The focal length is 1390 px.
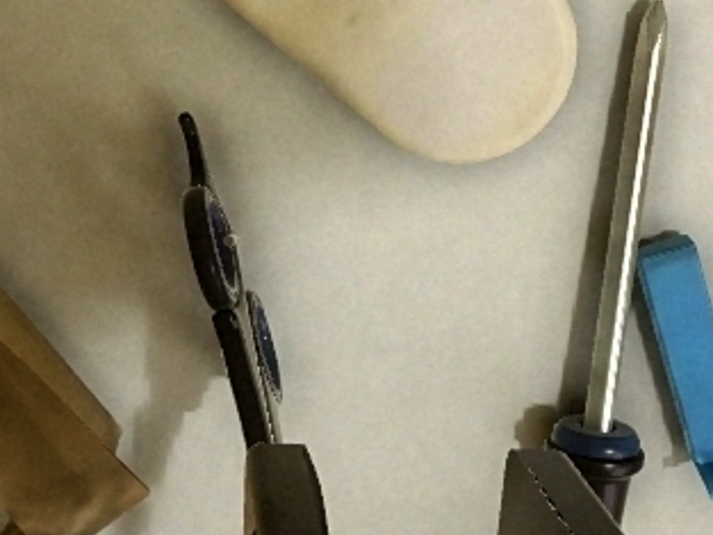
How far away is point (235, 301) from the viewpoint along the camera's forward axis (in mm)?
314

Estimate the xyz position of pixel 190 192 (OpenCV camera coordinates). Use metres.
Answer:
(-0.037, -0.017, 0.311)

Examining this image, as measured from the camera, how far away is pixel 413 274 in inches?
13.62

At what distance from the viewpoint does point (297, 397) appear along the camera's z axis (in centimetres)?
35.4

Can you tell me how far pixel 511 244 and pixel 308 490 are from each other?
199 mm

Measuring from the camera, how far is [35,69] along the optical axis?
0.330m

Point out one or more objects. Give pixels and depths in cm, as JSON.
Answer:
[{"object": "black scissors", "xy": [231, 310], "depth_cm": 30.9}, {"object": "white flat bottle opener", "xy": [456, 64], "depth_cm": 32.3}]

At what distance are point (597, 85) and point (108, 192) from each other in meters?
0.118

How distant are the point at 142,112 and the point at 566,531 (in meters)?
0.210

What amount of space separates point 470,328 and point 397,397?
0.025 m

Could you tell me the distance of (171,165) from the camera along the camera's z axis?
33.7cm

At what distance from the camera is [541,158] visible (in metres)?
0.339

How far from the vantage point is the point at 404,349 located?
351 mm

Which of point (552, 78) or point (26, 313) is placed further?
point (26, 313)

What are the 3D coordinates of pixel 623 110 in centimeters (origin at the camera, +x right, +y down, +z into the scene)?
(6.1, -3.6, 33.6)

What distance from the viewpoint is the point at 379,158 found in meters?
0.338

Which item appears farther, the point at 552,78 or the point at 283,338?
the point at 283,338
